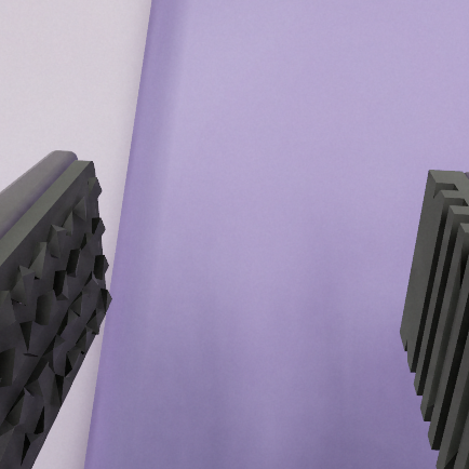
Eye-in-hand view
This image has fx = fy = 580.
| forward gap from the gripper tips along the tool axis to point (276, 206) | 2.8 inches |
